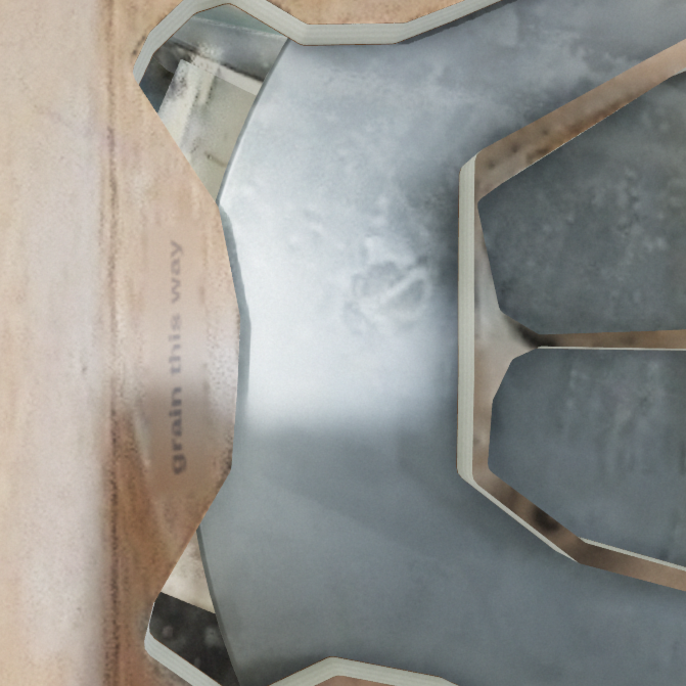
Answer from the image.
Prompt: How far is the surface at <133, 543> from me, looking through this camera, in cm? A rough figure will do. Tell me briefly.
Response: 18 cm or so.

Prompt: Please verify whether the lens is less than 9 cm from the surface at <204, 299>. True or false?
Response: false

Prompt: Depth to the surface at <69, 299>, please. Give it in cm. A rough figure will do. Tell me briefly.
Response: 18 cm or so.

